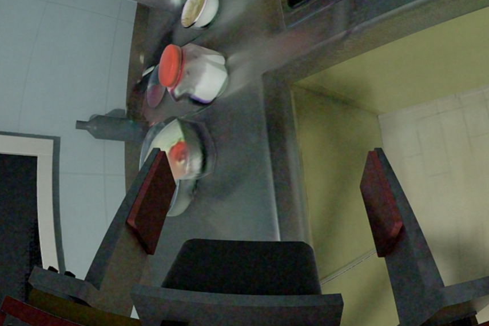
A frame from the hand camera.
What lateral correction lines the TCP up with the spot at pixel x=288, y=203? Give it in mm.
23 millimetres to the right, more or less.

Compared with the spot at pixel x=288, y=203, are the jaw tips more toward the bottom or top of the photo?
The jaw tips are closer to the top edge than the spot at pixel x=288, y=203.

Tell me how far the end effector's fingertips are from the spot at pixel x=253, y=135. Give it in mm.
I estimate 393 millimetres.

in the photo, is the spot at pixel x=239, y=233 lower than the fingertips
Yes.

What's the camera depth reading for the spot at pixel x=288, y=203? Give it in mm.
The depth is 495 millimetres.

